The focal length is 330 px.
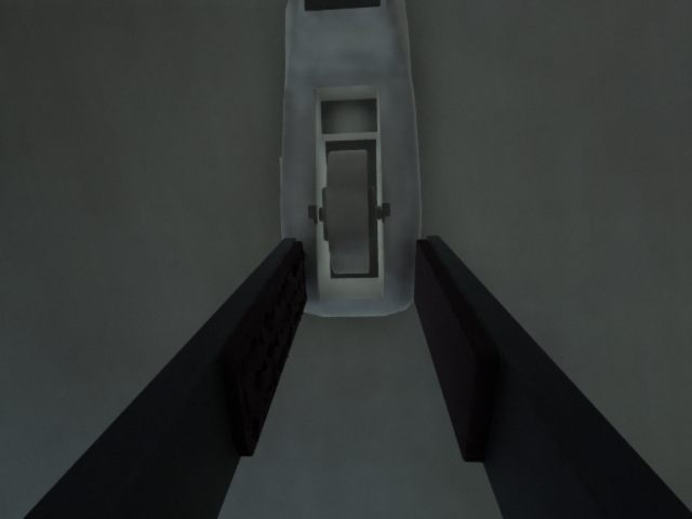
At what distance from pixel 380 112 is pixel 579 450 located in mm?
105

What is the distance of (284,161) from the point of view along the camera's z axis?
0.365 ft

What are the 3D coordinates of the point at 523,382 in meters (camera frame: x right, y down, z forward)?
(0.020, 0.014, 0.038)

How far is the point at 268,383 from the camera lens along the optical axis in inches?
2.41

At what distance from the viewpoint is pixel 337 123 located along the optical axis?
125 mm

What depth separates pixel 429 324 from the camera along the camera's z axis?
7.5 cm

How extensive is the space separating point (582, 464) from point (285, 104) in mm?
119

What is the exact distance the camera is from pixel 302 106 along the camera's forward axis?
11.2 cm

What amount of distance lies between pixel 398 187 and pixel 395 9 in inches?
1.97

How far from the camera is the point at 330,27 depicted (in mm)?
96

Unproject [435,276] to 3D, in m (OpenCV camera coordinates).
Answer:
(0.018, 0.003, 0.069)

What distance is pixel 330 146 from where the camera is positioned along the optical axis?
138mm

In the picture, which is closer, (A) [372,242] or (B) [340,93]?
(B) [340,93]

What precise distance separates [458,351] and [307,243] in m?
0.065

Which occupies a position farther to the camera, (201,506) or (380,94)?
(380,94)

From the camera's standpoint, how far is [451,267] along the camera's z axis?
0.071m

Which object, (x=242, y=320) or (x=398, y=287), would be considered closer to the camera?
(x=242, y=320)

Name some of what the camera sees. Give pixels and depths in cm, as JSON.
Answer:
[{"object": "white tape core ring", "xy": [351, 225], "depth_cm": 9.5}]
